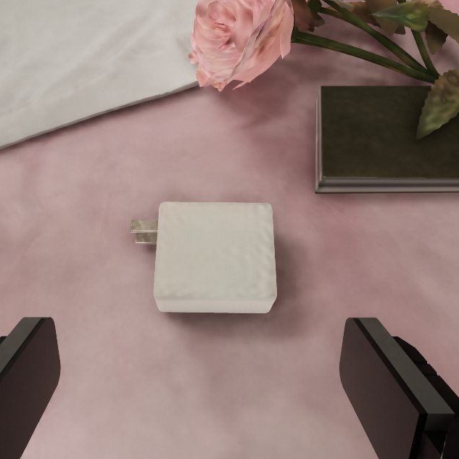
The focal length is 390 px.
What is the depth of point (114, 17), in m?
0.270
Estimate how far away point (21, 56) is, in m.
0.254
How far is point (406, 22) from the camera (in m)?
0.181
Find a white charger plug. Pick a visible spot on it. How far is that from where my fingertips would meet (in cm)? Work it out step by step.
Where the fingertips would meet: at (199, 337), depth ≈ 11.4 cm
White charger plug: at (222, 249), depth ≈ 16.9 cm
Ahead = object depth - fingertip depth = 16.9 - 11.4 = 5.5 cm
Right of the fingertips ≈ 0.9 cm
Down from the fingertips ≈ -2.4 cm
Total distance = √(ahead² + right² + down²) = √(5.5² + 0.9² + (-2.4)²) = 6.1 cm
